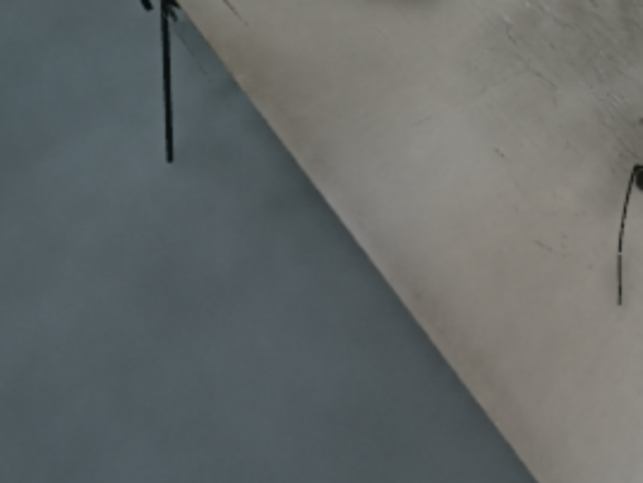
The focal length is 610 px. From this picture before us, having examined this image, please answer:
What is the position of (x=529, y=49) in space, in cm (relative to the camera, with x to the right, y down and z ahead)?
(26.7, -24.6, 73.1)

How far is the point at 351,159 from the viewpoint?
744mm

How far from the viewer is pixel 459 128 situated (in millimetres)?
720

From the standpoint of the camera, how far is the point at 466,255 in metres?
0.664

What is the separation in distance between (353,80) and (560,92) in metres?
0.262

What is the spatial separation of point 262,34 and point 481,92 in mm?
307

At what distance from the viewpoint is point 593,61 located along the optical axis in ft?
2.301

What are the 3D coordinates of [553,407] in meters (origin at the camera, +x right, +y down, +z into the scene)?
(0.235, 0.168, 0.586)

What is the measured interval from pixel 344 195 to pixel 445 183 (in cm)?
11.9

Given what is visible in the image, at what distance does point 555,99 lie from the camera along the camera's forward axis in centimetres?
69.8

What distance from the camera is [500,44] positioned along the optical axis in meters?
0.745

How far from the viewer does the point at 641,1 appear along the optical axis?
2.334 feet

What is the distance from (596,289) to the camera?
2.004ft

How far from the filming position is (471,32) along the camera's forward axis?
762 millimetres

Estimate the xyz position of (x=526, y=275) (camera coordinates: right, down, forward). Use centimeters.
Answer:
(22.7, 3.7, 63.8)

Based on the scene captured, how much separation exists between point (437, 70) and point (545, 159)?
0.606 ft
